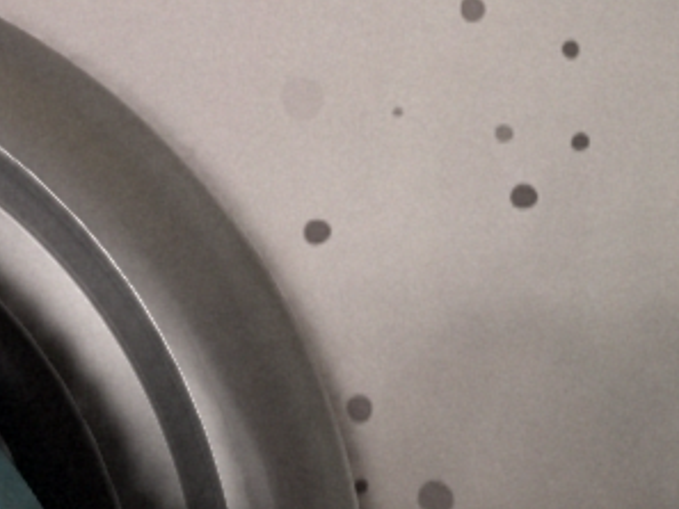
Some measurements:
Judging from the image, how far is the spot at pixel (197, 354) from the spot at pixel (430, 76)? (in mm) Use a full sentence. The Euclidean distance from the spot at pixel (197, 354) to the spot at pixel (430, 76) measures 37 mm.
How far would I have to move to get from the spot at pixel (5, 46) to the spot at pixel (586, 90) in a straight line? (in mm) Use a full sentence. The vector from the spot at pixel (5, 46) to the spot at pixel (586, 90) has a length of 56 mm.
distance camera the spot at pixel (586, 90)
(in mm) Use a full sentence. Relative to the camera, the spot at pixel (586, 90) sits at a depth of 172 mm.
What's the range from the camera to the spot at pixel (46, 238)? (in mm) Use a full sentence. The camera is separated from the spot at pixel (46, 238) by 170 mm.
